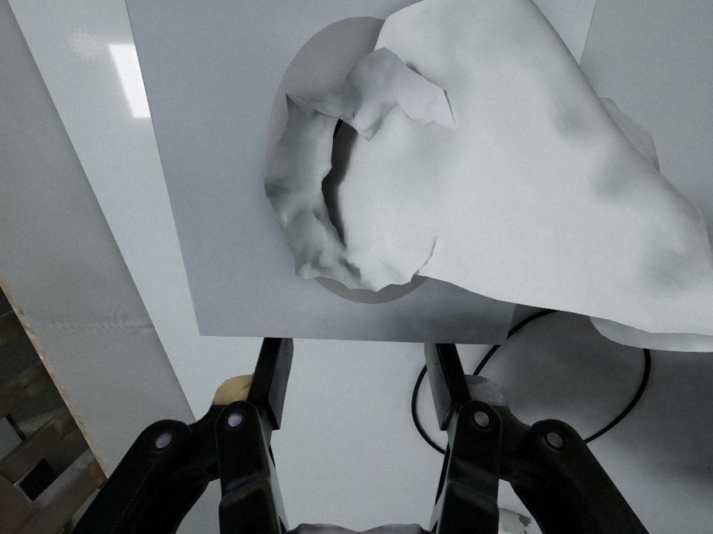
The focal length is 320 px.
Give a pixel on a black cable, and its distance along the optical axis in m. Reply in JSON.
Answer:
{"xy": [644, 382], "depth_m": 0.284}

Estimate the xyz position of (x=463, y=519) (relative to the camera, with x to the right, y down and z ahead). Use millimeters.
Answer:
(23, 55, 70)

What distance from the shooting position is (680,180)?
0.700ft

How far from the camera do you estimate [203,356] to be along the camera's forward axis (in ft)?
0.897

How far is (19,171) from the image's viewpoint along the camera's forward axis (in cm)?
21.4

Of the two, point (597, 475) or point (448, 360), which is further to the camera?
point (448, 360)

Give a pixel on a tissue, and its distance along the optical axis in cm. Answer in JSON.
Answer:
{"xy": [446, 85], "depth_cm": 5.4}

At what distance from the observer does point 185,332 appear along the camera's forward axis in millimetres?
263

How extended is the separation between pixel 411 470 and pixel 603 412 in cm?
19.7

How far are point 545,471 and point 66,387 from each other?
387 mm

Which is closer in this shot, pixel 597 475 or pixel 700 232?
pixel 700 232

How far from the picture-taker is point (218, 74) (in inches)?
3.06

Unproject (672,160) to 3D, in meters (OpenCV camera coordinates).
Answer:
(0.207, -0.070, 0.208)

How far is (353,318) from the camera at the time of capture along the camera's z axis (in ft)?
0.353

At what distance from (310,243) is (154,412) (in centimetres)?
33.4

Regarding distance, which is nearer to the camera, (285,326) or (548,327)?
(285,326)

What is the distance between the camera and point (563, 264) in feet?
0.169

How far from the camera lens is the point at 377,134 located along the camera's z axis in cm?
6.8

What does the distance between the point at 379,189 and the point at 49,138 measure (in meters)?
0.254
